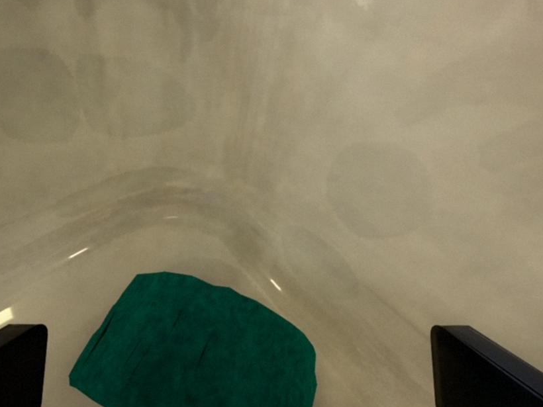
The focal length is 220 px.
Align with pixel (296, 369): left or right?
Right

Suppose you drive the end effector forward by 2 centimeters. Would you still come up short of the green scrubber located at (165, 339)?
Nope

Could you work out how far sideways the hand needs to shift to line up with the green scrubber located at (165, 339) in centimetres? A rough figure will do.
Left 2 centimeters

